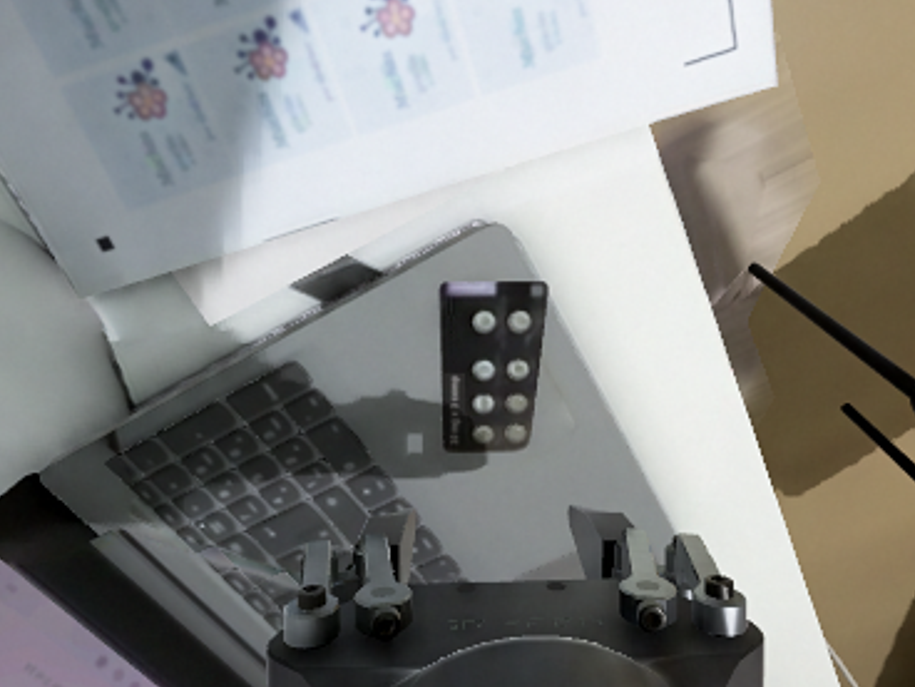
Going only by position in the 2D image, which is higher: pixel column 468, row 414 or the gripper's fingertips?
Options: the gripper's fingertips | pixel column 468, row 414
pixel column 468, row 414
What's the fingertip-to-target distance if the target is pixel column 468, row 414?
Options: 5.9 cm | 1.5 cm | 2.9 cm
5.9 cm
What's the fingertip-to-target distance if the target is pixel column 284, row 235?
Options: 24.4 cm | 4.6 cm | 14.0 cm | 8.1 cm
14.0 cm
